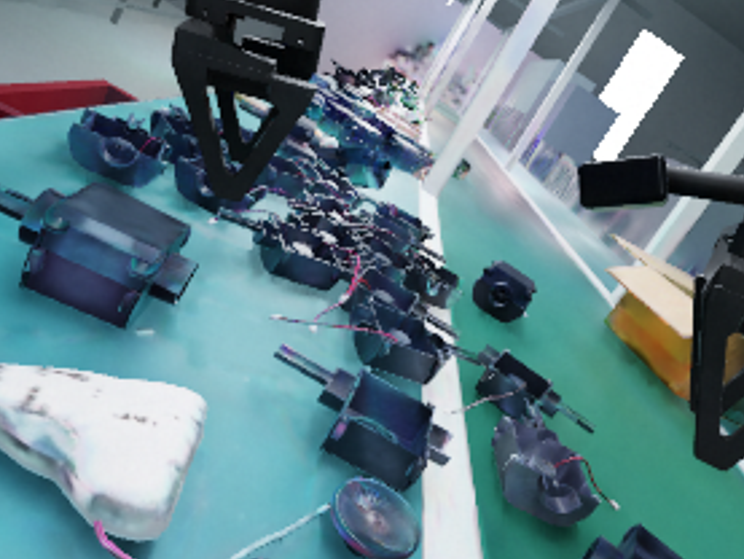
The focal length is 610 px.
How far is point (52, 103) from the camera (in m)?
1.392
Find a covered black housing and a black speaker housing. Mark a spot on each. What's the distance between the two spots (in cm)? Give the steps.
Covered black housing: pixel (81, 235), depth ≈ 30.9 cm
Black speaker housing: pixel (560, 498), depth ≈ 40.5 cm
Gap across the image ≈ 30.9 cm
Depth gap = 40.5 - 30.9 = 9.6 cm
Distance = sqrt(gap across the image^2 + depth gap^2) = sqrt(30.9^2 + 9.6^2) = 32.4 cm
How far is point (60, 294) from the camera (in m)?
0.321
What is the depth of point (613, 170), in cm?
29.6
